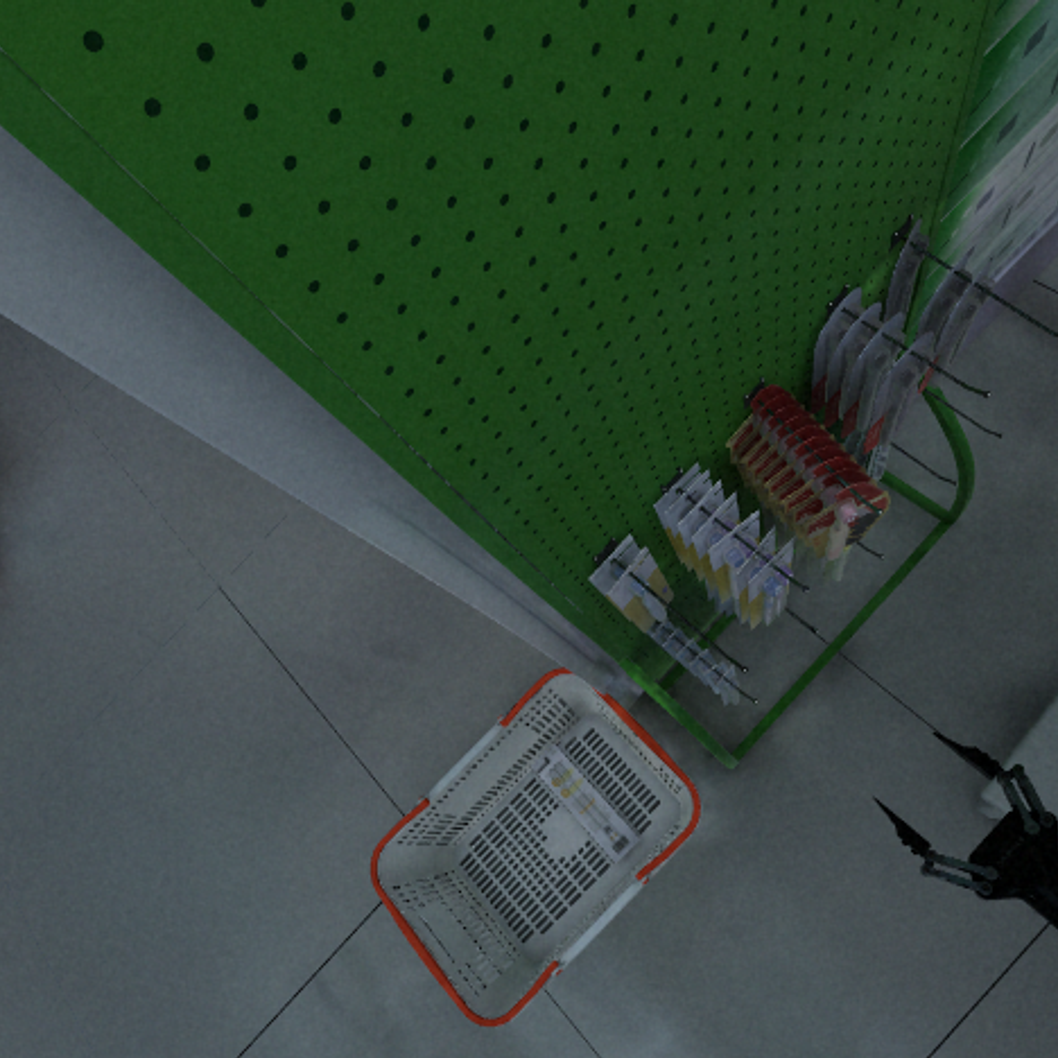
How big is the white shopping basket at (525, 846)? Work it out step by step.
Physical span ≈ 51.4 cm
Edges: (419, 956), (646, 729)
Span in the image = √((646 − 419)² + (956 − 729)²) = 321 px
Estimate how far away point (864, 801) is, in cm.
138.6
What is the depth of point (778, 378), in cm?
86.1
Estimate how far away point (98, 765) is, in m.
1.86
